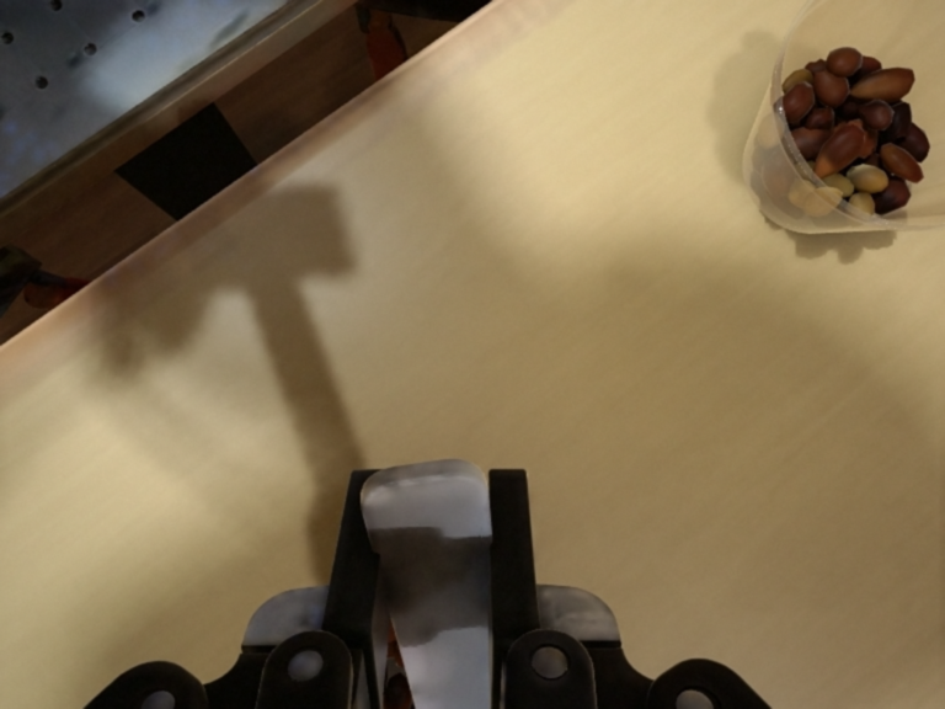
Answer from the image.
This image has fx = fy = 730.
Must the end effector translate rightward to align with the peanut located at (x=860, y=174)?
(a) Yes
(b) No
a
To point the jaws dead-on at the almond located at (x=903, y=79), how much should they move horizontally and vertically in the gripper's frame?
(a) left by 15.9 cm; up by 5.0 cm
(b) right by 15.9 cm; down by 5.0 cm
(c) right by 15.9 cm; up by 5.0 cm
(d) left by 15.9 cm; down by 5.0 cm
c
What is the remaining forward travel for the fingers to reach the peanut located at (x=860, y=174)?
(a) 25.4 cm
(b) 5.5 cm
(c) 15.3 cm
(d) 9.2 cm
c
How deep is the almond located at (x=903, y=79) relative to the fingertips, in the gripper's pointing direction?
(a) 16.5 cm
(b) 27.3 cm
a
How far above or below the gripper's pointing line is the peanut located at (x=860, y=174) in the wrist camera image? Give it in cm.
Up by 1.9 cm.
